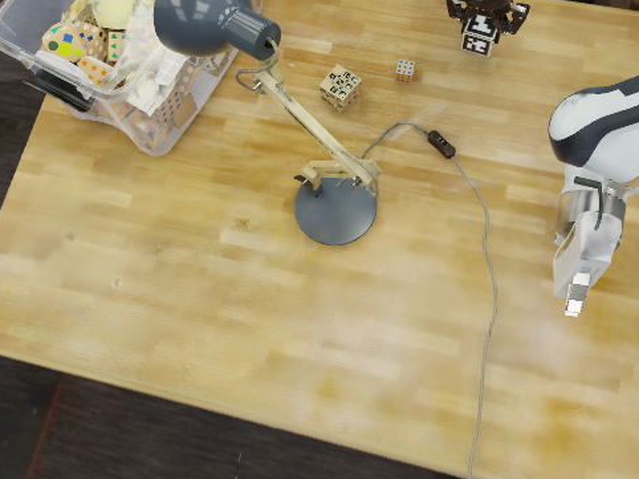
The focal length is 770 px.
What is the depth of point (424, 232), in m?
1.369
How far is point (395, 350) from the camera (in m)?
1.306
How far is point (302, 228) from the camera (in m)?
1.390
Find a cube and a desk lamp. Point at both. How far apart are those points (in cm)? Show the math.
Cube: pixel (337, 85), depth ~ 142.2 cm
Desk lamp: pixel (190, 23), depth ~ 107.1 cm
Gap across the image ~ 23.0 cm
Depth gap = 142.2 - 107.1 = 35.1 cm
Distance = sqrt(gap across the image**2 + depth gap**2) = sqrt(23.0**2 + 35.1**2) = 42.0 cm
